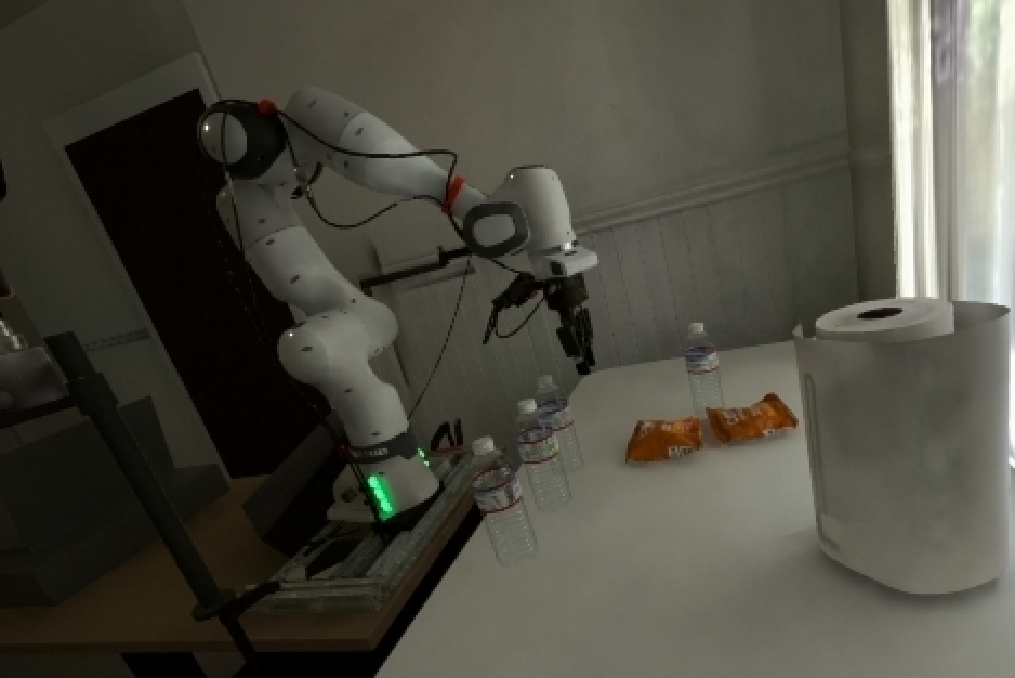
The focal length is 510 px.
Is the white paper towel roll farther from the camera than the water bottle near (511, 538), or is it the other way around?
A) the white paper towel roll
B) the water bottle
B)
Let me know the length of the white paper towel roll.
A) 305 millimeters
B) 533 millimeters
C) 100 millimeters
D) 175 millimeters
A)
